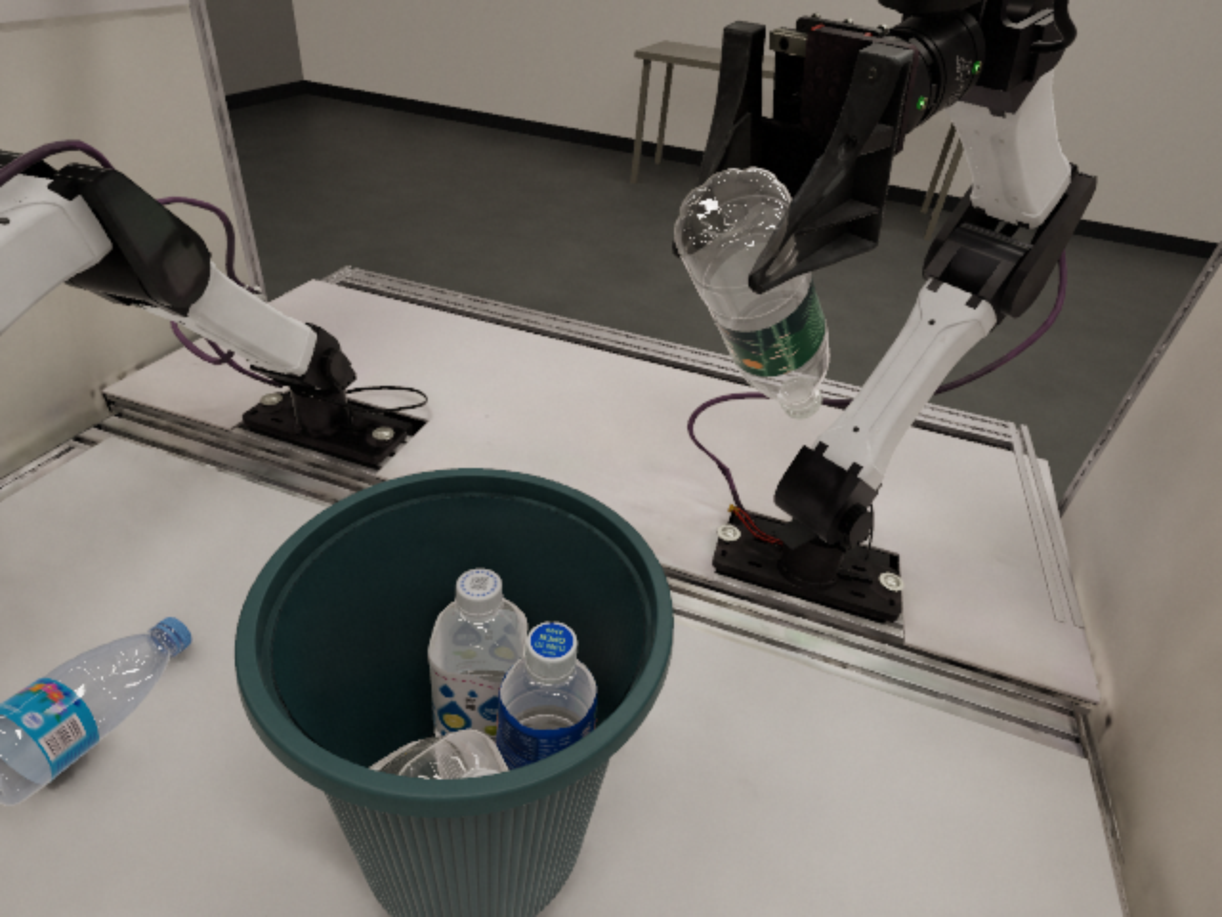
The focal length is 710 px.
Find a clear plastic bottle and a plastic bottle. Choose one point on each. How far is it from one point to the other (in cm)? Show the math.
Clear plastic bottle: at (736, 211), depth ~ 37.4 cm
Plastic bottle: at (29, 725), depth ~ 49.4 cm
Difference across the image ~ 56.8 cm
Depth difference = 49.4 - 37.4 = 12.0 cm
Total distance = sqrt(difference across the image**2 + depth difference**2) = sqrt(56.8**2 + 12.0**2) = 58.1 cm
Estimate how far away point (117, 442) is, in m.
0.855
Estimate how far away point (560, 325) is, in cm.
120.9
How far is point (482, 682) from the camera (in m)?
0.471
